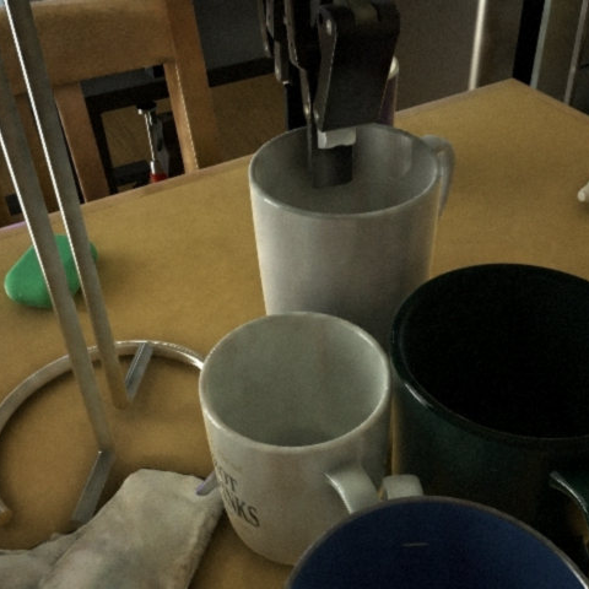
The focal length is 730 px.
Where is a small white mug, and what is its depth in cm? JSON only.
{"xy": [325, 383], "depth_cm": 33.9}
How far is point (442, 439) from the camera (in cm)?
26.9
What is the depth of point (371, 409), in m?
0.321
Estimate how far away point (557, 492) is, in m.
0.267
